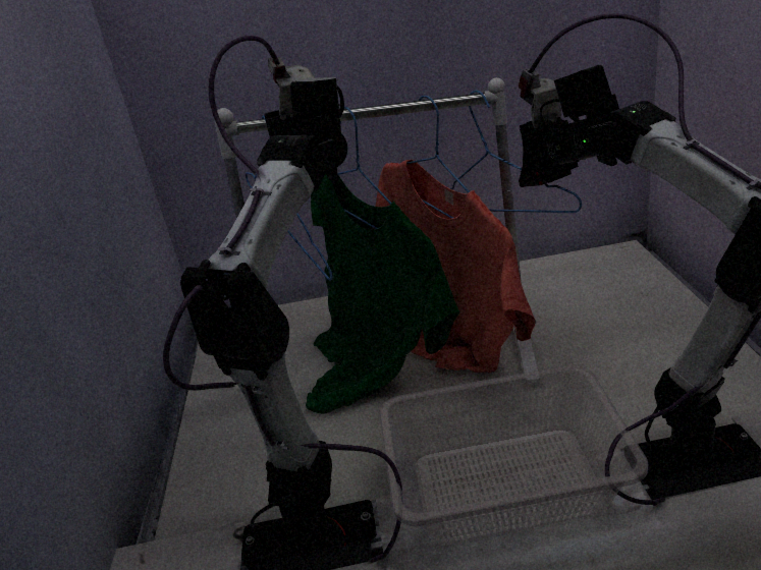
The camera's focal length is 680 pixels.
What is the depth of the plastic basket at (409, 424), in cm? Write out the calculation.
Physical size ~ 24.4 cm
Opposite edges: (500, 377), (528, 528)
Apparent size = sqrt((528 - 500)**2 + (528 - 377)**2) = 154 px
Distance = focal length * physical size / apparent size = 680 * 24.4 / 154 = 107.7 cm
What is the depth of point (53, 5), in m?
1.16
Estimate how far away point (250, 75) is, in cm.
145.4
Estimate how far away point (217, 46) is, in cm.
141.6
